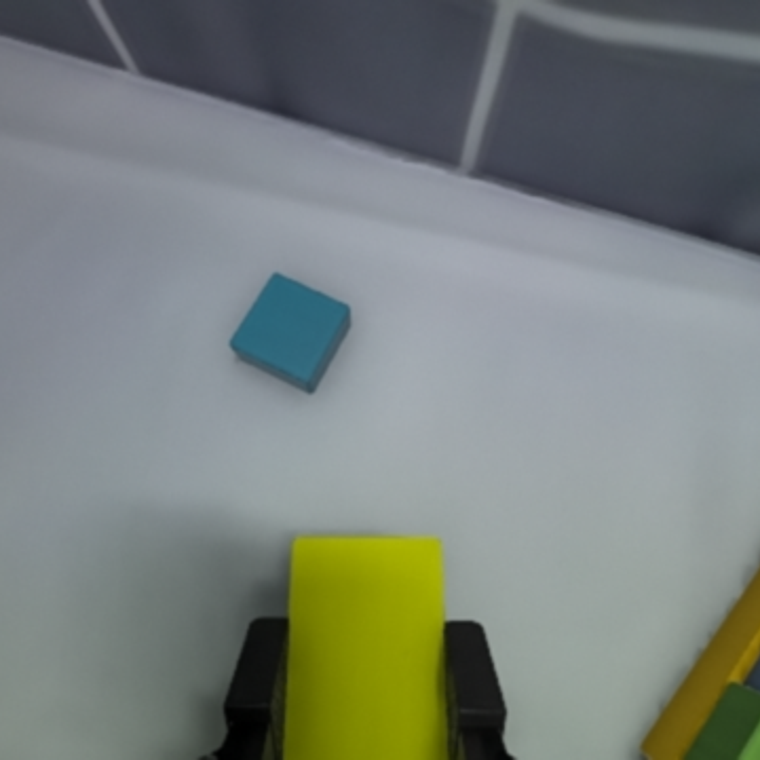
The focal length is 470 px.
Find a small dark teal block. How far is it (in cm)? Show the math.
Pixel: (290, 351)
Edges: (250, 310), (335, 352)
Size in pixels = sqrt((335 - 250)^2 + (352 - 310)^2) = 95 px
Real size ≈ 3.2 cm
Distance from the camera = focal length * real size / size in pixels = 470 * 3.2 / 95 = 15.8 cm
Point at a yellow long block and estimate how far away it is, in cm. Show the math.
Pixel: (355, 678)
Edges: (289, 648), (442, 648)
Size in pixels = 442 - 289 = 153 px
Real size ≈ 2.9 cm
Distance from the camera = focal length * real size / size in pixels = 470 * 2.9 / 153 = 8.9 cm
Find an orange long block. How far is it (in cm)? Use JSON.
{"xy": [733, 647], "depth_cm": 13.3}
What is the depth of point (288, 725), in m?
0.09
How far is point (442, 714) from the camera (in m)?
0.09
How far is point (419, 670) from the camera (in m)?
0.09
